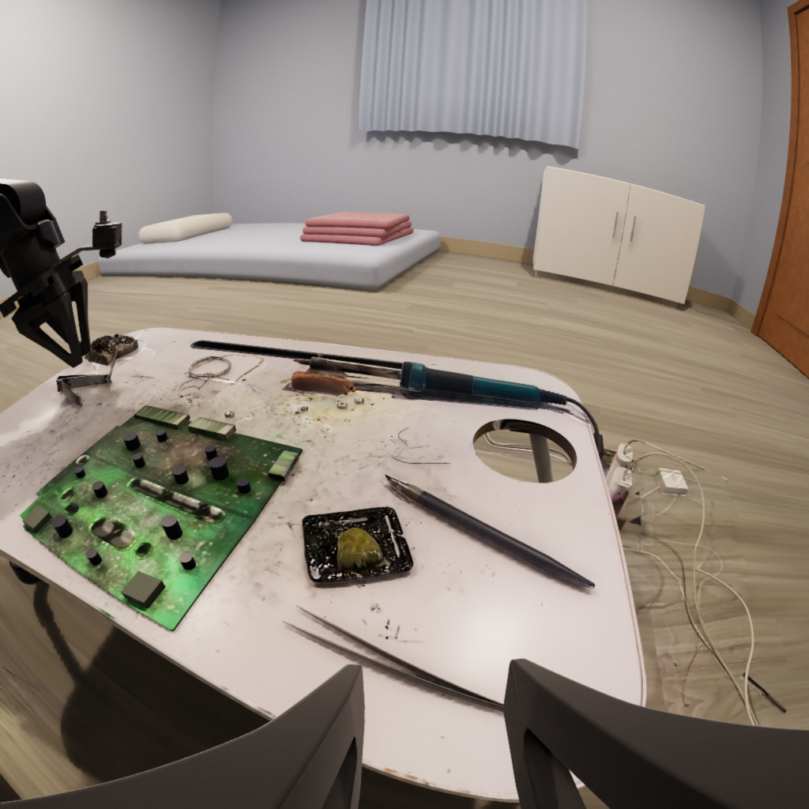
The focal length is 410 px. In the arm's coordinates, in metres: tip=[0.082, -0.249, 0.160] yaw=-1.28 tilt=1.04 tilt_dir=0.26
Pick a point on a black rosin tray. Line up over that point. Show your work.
Black rosin tray: at (346, 548)
Going straight down, the gripper lands at: (405, 764)
Offset right in the picture: about -0.032 m
Offset up in the picture: about 0.110 m
Picture right, in the arm's axes = (cos(yaw), sin(yaw)) = (cos(-1.28), sin(-1.28)) = (0.287, -0.958)
Picture up, in the arm's axes = (-sin(yaw), cos(yaw)) = (0.958, 0.287)
Move = offset right * picture right + offset up * picture up = -0.032 * (0.287, -0.958) + 0.110 * (0.958, 0.287) = (0.096, 0.062) m
Goal = tip + move = (0.082, -0.249) + (0.096, 0.062) = (0.178, -0.187) m
Distance to move = sqrt(0.096^2 + 0.062^2) = 0.114 m
Lined up already (within 0.02 m)? 0.114 >= 0.02, so no
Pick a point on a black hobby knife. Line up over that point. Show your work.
Black hobby knife: at (465, 519)
Going straight down, the gripper lands at: (405, 764)
Offset right in the picture: about 0.035 m
Offset up in the picture: about 0.137 m
Picture right, in the arm's axes = (cos(yaw), sin(yaw)) = (cos(-1.28), sin(-1.28)) = (0.287, -0.958)
Picture up, in the arm's axes = (-sin(yaw), cos(yaw)) = (0.958, 0.287)
Move = offset right * picture right + offset up * picture up = 0.035 * (0.287, -0.958) + 0.137 * (0.958, 0.287) = (0.141, 0.006) m
Goal = tip + move = (0.082, -0.249) + (0.141, 0.006) = (0.223, -0.243) m
Distance to move = sqrt(0.141^2 + 0.006^2) = 0.141 m
Lined up already (within 0.02 m)? 0.141 >= 0.02, so no
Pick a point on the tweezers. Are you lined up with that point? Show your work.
Tweezers: at (458, 690)
Going straight down, the gripper lands at: (405, 764)
Offset right in the picture: about 0.023 m
Offset up in the picture: about 0.034 m
Picture right, in the arm's axes = (cos(yaw), sin(yaw)) = (cos(-1.28), sin(-1.28)) = (0.287, -0.958)
Picture up, in the arm's axes = (-sin(yaw), cos(yaw)) = (0.958, 0.287)
Move = offset right * picture right + offset up * picture up = 0.023 * (0.287, -0.958) + 0.034 * (0.958, 0.287) = (0.039, -0.012) m
Goal = tip + move = (0.082, -0.249) + (0.039, -0.012) = (0.121, -0.261) m
Distance to move = sqrt(0.039^2 + (-0.012)^2) = 0.041 m
Lined up (within 0.02 m)? 0.041 >= 0.02, so no
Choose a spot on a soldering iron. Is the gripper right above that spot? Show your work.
Soldering iron: at (434, 381)
Going straight down, the gripper lands at: (405, 764)
Offset right in the picture: about 0.025 m
Offset up in the picture: about 0.295 m
Picture right, in the arm's axes = (cos(yaw), sin(yaw)) = (cos(-1.28), sin(-1.28)) = (0.287, -0.958)
Picture up, in the arm's axes = (-sin(yaw), cos(yaw)) = (0.958, 0.287)
Move = offset right * picture right + offset up * picture up = 0.025 * (0.287, -0.958) + 0.295 * (0.958, 0.287) = (0.290, 0.061) m
Goal = tip + move = (0.082, -0.249) + (0.290, 0.061) = (0.372, -0.188) m
Distance to move = sqrt(0.290^2 + 0.061^2) = 0.296 m
Lined up (within 0.02 m)? 0.296 >= 0.02, so no
